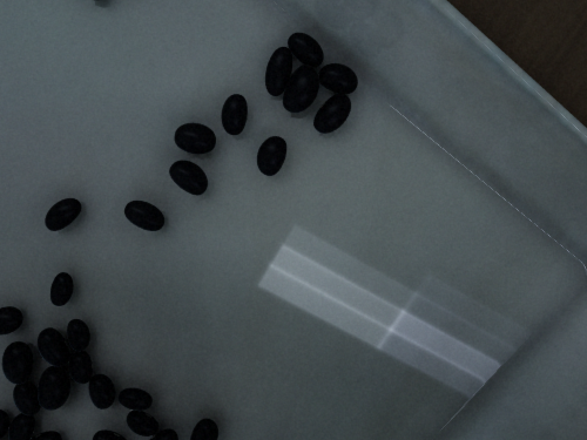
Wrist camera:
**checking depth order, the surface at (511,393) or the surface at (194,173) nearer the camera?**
The surface at (194,173)

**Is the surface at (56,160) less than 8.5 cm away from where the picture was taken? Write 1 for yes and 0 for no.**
0

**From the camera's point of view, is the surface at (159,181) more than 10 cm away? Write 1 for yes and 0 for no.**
1

